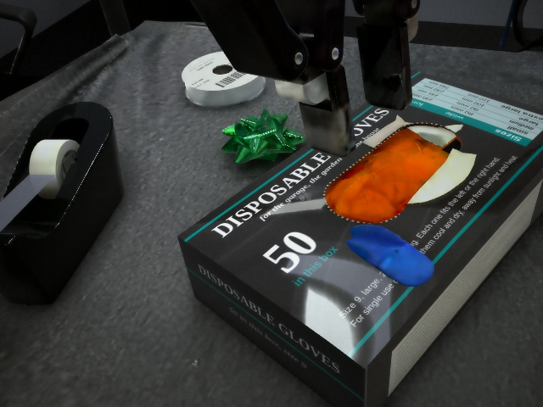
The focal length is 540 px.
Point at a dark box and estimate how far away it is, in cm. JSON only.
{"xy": [270, 297], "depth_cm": 26.5}
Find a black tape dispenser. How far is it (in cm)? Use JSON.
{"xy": [44, 229], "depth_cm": 33.8}
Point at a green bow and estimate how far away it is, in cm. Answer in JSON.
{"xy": [254, 135], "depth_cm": 43.4}
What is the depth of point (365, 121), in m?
0.38
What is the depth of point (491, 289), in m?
0.33
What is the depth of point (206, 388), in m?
0.29
